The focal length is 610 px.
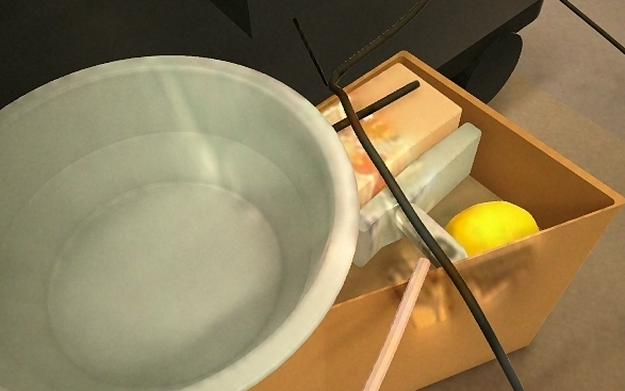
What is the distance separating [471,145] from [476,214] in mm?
67

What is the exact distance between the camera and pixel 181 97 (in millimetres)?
424

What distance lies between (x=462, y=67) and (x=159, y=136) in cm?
44.0

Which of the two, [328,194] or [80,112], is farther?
[80,112]

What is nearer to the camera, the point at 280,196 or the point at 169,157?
the point at 280,196

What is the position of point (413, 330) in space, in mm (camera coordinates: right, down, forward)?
(81, 108, 482)

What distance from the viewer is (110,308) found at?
1.295ft

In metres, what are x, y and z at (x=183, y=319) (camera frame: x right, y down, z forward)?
(-0.083, 0.079, 0.389)

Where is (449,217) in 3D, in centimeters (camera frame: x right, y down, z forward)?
(11.8, 1.9, 51.8)

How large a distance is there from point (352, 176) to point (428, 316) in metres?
0.172

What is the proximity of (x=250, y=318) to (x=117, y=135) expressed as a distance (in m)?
0.163

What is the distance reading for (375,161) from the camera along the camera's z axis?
42.0 cm

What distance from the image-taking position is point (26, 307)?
0.381 meters

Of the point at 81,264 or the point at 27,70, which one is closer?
the point at 81,264

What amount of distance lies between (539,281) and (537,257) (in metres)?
0.055

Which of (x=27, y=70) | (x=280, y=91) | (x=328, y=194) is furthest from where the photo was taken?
(x=27, y=70)

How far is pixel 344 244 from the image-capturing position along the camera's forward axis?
0.324m

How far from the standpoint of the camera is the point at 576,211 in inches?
18.74

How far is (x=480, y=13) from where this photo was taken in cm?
76.0

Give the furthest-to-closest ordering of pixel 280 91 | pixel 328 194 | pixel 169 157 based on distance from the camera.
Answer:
pixel 169 157 > pixel 280 91 > pixel 328 194

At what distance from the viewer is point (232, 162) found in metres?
0.440

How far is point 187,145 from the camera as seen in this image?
444 mm

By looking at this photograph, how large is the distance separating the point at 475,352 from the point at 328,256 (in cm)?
33.5
